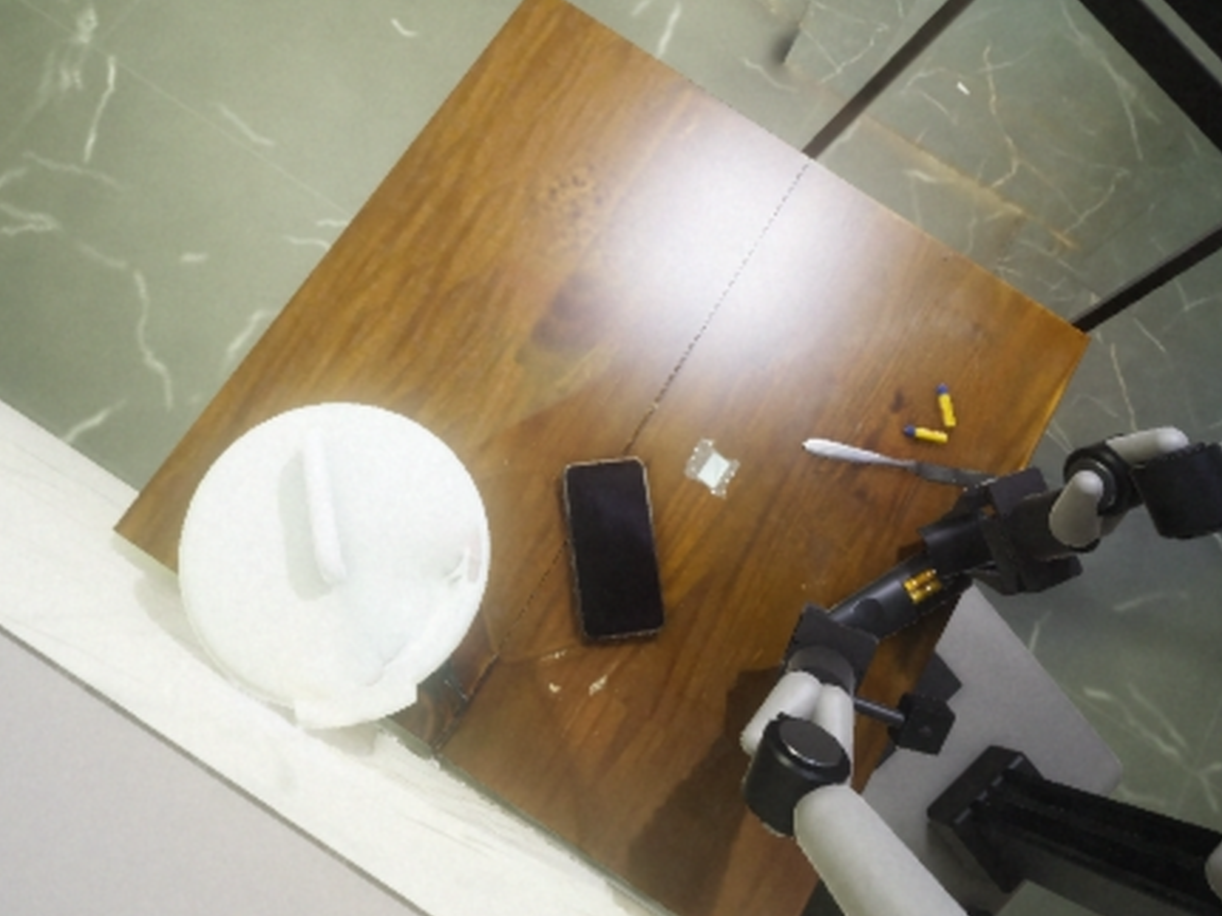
**What's the grasp width for the black phone at pixel column 622, row 526? Roughly is fine.**
about 3 inches

**how long is the black phone at pixel column 622, row 526
Roughly is fine.**
about 7 inches

**For a two-finger grasp, how wide is the white rice cooker at pixel column 392, row 574? Roughly is fine.**
about 9 inches

**Which one is deeper in the image, the silver knife at pixel column 942, row 475 or the white rice cooker at pixel column 392, row 574?**
the silver knife

**So how far is the black phone at pixel column 622, row 526 from the silver knife at pixel column 942, row 475? Roughly is fine.**
about 14 inches

